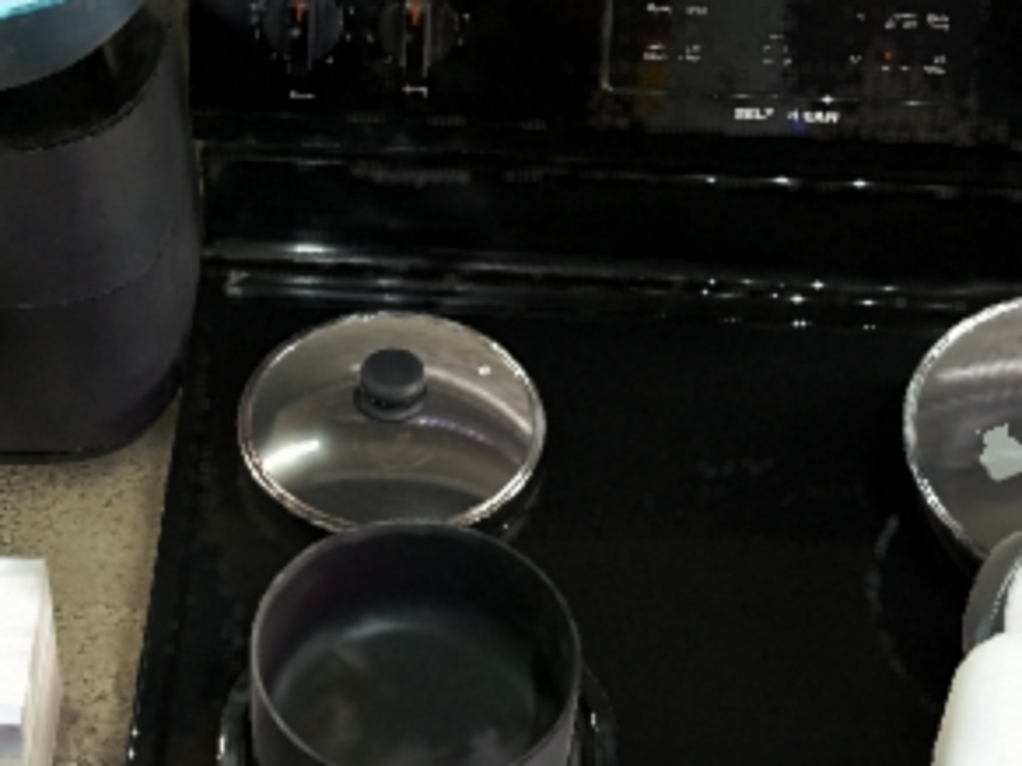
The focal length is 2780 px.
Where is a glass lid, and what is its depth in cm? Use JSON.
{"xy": [439, 452], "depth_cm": 173.1}
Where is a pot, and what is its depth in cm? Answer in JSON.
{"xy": [439, 666], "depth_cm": 164.0}
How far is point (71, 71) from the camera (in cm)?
169.9
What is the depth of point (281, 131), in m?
1.815
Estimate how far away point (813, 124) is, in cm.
176.9
